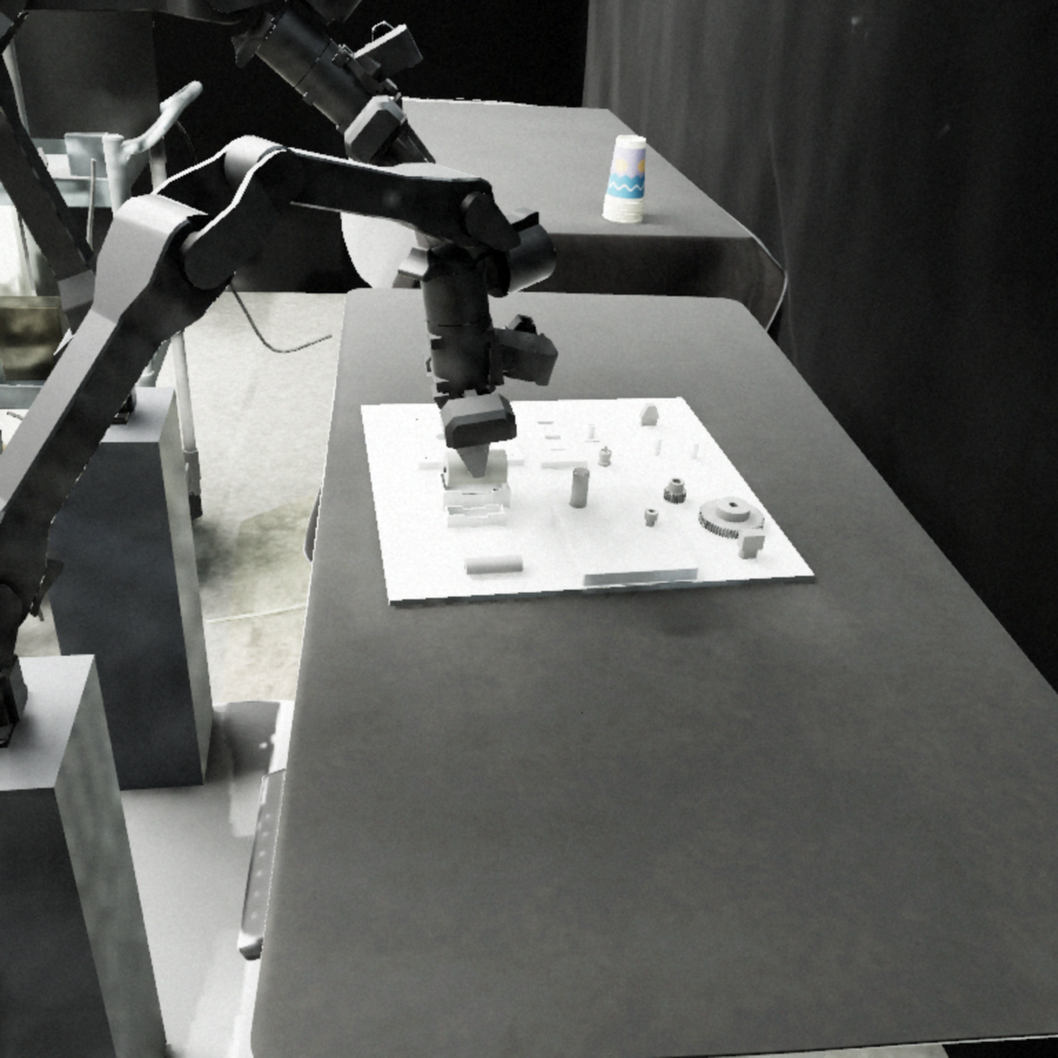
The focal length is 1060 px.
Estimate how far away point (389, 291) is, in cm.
155.5
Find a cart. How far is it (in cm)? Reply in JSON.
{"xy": [108, 197], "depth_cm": 172.3}
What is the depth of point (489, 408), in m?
0.898
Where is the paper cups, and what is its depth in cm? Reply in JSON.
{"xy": [621, 189], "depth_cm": 193.0}
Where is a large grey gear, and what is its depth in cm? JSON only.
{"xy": [728, 514], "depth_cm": 100.9}
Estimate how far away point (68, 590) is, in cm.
119.2
